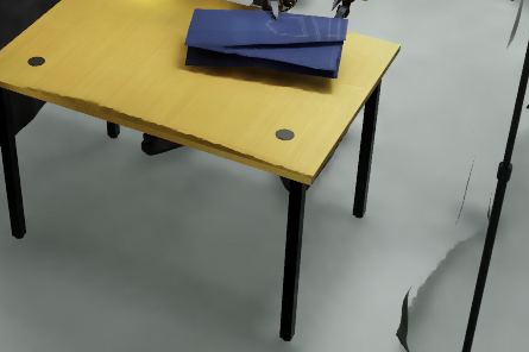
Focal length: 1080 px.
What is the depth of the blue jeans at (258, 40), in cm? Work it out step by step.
True size ≈ 50.8 cm
Edge pixels: (186, 34), (342, 48)
Size in the image = √((342 − 186)² + (48 − 34)²) = 157 px
Depth = focal length × true size ÷ size in the image = 1080 × 50.8 ÷ 157 = 349.5 cm
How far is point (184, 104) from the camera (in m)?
3.430
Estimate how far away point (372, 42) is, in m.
3.716
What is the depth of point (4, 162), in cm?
382.5
